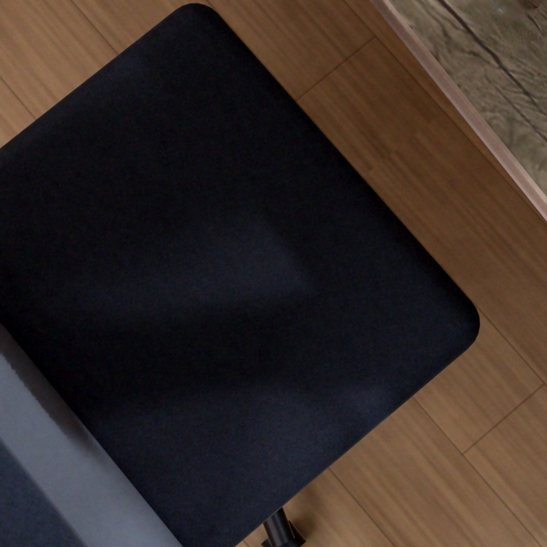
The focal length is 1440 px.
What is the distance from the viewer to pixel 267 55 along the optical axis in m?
2.067

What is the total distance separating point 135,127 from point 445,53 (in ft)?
1.361

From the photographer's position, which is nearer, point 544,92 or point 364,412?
point 544,92

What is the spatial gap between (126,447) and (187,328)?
14.0 centimetres

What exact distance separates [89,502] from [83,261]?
62.9cm

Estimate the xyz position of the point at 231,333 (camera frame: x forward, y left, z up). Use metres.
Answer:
(1.524, 0.045, -0.063)

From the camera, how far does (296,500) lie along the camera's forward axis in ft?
6.381

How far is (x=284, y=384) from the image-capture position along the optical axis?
1513mm

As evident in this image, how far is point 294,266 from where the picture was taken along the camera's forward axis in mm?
1537

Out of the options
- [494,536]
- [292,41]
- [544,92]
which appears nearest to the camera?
[544,92]

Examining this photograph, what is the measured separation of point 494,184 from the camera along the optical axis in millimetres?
2026

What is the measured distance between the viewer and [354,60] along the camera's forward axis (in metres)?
2.064

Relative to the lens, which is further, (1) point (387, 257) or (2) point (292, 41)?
(2) point (292, 41)

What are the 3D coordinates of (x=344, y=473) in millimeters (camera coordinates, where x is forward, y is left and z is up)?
(1951, -96, -270)

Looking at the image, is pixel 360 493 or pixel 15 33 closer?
pixel 360 493

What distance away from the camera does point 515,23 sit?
1293 millimetres

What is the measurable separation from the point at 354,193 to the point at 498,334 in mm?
514

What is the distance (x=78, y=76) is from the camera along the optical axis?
2.064 meters

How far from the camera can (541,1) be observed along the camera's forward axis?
129.6cm

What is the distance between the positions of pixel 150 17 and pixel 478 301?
0.621m

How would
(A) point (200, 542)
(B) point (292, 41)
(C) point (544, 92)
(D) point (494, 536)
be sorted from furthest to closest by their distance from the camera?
(B) point (292, 41) > (D) point (494, 536) > (A) point (200, 542) > (C) point (544, 92)

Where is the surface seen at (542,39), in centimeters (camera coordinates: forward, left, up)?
(128.9, -24.1, 20.9)

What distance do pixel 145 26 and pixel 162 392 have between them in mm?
743
